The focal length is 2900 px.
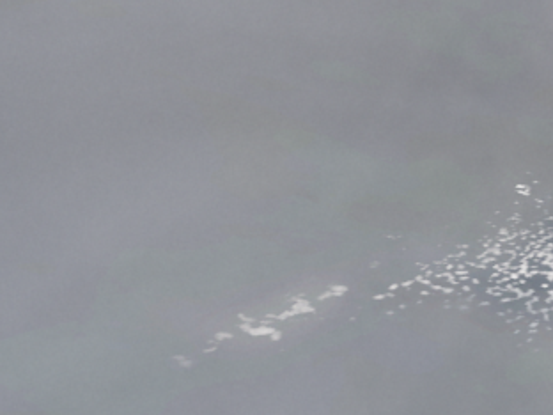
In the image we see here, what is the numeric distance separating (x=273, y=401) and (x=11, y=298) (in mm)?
88

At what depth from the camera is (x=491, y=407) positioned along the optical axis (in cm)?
77.7

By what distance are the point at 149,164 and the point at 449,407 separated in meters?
0.15

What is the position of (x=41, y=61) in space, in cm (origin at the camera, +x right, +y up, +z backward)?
(-7.6, 4.8, -94.4)

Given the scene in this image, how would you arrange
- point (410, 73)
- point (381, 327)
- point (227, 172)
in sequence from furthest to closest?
point (410, 73), point (227, 172), point (381, 327)

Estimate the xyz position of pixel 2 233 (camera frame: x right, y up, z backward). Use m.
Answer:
(-0.080, -0.007, -0.848)

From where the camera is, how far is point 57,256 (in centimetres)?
83.8

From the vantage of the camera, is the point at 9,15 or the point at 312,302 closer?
the point at 312,302

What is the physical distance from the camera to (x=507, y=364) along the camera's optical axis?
795mm

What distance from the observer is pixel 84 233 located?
85.0 cm

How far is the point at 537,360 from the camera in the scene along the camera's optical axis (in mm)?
797

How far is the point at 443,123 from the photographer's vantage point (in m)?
0.92

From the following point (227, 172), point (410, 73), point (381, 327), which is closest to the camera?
point (381, 327)

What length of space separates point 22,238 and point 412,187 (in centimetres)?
12.1

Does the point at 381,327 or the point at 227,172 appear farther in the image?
the point at 227,172

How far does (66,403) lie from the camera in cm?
77.2

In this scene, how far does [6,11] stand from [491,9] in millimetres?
165

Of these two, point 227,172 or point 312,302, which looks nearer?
point 312,302

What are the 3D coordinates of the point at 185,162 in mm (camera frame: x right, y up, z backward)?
(-28, 14, -888)

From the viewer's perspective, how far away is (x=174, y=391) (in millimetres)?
779

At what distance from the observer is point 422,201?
2.861 feet

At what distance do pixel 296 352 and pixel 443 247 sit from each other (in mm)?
73

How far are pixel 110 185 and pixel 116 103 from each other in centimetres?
5.2
